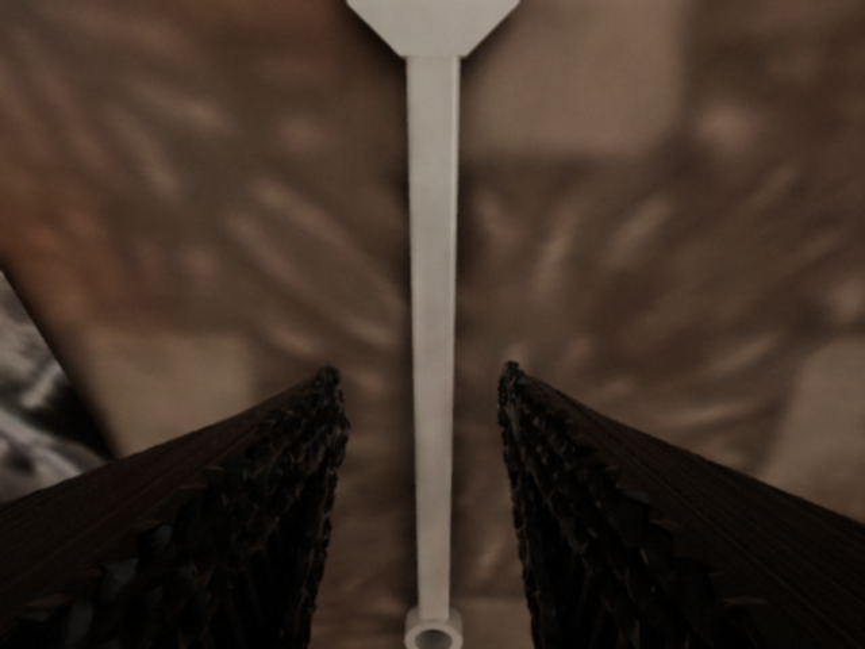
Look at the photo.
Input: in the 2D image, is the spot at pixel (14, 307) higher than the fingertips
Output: Yes.
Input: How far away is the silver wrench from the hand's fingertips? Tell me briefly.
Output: Around 6.8 centimetres, I'd say.
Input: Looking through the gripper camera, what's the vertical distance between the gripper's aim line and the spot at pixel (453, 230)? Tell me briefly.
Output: Looks like 3.3 centimetres up.
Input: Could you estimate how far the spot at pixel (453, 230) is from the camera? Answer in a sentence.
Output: It's 9.7 centimetres away.
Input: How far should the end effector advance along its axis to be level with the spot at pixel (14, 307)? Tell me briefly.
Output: Roughly 1.8 centimetres ahead of the tips.
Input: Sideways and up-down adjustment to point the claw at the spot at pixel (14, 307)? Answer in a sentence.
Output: Shift it 9.9 centimetres to the left and 1.3 centimetres up.
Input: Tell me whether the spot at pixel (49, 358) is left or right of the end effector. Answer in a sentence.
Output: I'm going with left.
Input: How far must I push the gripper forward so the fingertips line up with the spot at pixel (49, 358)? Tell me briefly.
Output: 1.7 centimetres along the approach axis.
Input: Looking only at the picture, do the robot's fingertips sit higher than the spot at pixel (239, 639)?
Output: Yes.
